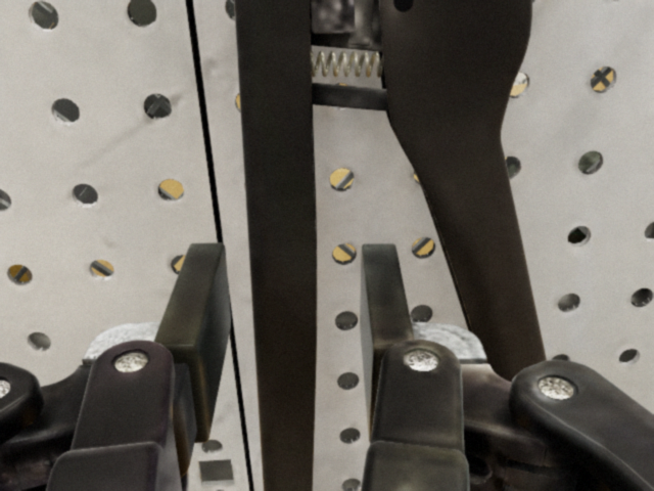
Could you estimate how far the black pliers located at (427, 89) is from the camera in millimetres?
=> 134 mm.
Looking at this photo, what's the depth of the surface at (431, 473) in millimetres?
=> 74 mm.
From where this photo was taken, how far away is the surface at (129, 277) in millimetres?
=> 211 mm.
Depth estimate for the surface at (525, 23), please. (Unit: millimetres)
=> 130 mm.
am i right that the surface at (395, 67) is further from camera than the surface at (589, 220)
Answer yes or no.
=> No.
